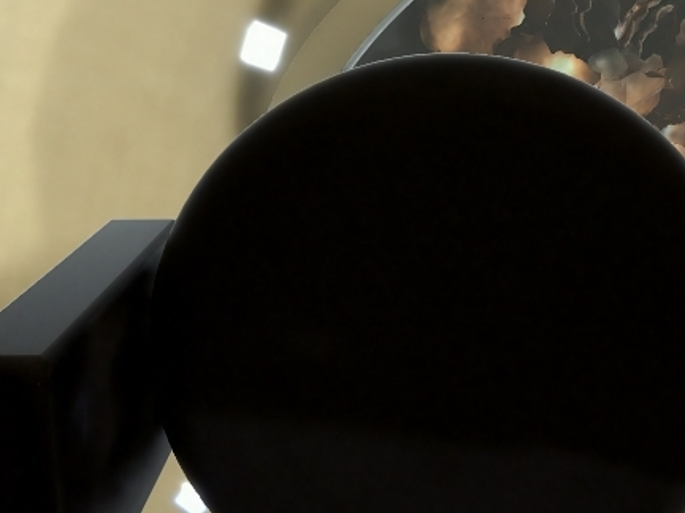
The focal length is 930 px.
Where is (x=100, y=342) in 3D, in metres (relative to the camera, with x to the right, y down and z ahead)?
(-0.018, 0.006, 0.071)

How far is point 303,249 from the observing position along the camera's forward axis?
79 mm

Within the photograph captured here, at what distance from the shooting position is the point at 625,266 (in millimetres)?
77

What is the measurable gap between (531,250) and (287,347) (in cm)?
2.3

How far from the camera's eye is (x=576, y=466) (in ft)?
0.274

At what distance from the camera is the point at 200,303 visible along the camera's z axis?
0.080 meters

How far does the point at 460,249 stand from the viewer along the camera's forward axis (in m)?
0.078

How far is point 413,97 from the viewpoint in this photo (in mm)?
74

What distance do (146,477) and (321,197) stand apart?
0.029m

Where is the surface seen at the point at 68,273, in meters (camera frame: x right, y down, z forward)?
(-0.022, 0.001, 0.078)

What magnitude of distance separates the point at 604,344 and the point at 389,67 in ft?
0.099

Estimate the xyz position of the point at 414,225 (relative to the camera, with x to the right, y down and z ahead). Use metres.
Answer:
(0.006, -0.003, 0.078)

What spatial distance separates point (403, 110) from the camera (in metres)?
0.074

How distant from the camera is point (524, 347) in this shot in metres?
0.081

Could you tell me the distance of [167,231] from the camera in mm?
90

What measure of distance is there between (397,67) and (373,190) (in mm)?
10

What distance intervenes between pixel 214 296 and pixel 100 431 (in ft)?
0.047

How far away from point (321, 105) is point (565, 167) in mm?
21
